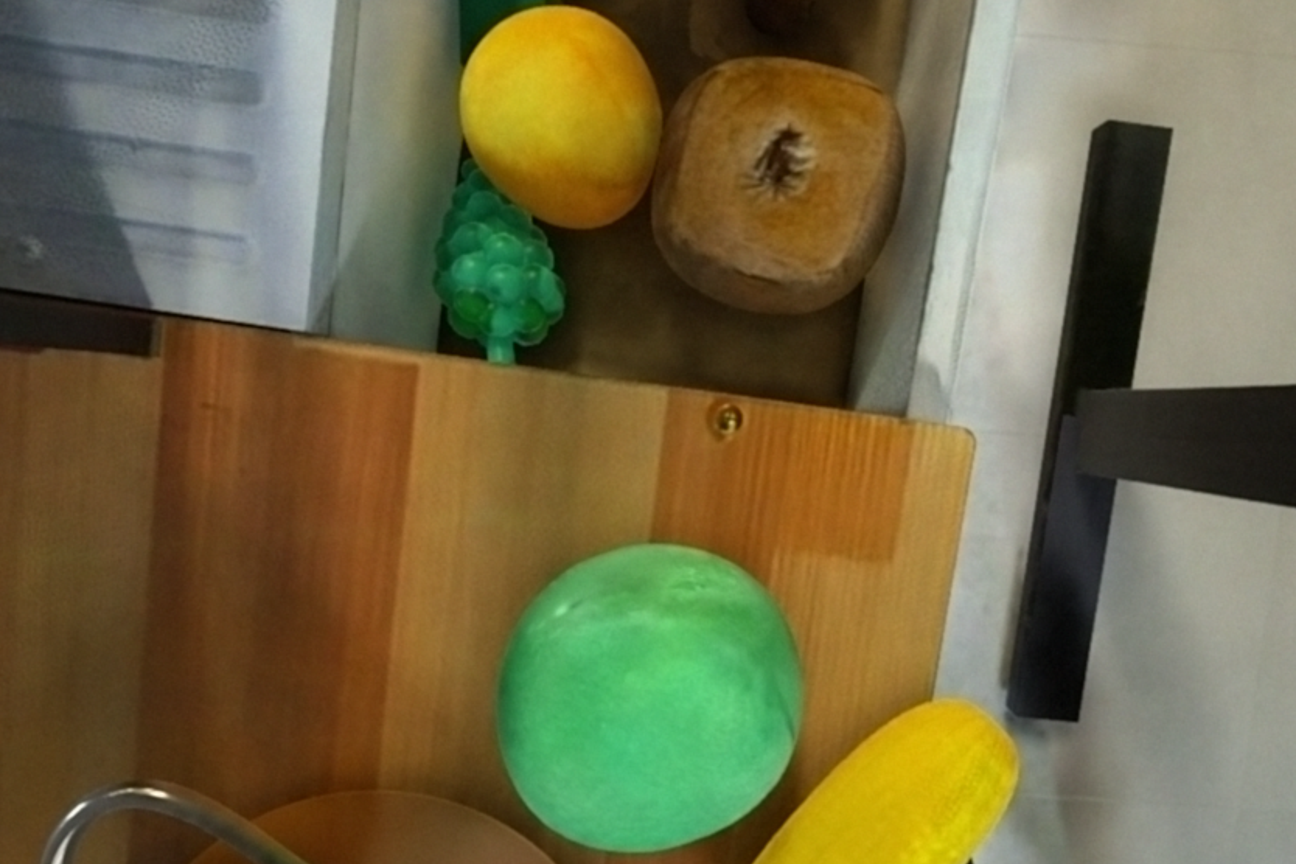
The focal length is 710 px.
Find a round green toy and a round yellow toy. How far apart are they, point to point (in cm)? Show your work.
Round green toy: at (704, 700), depth ≈ 11.8 cm
Round yellow toy: at (599, 111), depth ≈ 20.1 cm
Gap across the image ≈ 14.2 cm
Depth gap = 20.1 - 11.8 = 8.3 cm
Total distance = sqrt(gap across the image^2 + depth gap^2) = sqrt(14.2^2 + 8.3^2) = 16.4 cm
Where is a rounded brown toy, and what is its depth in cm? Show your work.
Pixel: (816, 181)
Edge pixels: (657, 160), (898, 211)
Apparent size = sqrt((898 - 657)^2 + (211 - 160)^2) = 246 px
Real size ≈ 7.2 cm
Depth = focal length * real size / apparent size = 710 * 7.2 / 246 = 20.8 cm
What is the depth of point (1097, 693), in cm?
78.2
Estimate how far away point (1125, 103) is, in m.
0.724
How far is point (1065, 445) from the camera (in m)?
0.721
